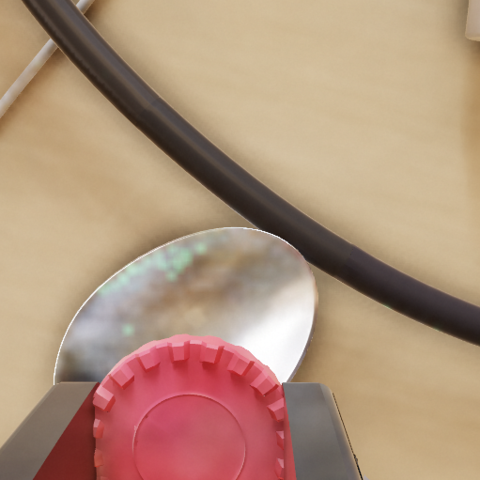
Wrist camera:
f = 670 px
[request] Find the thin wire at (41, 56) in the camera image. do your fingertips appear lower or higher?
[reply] lower
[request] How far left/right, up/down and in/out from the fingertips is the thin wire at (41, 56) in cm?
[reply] left 3.4, up 6.5 and forward 3.9
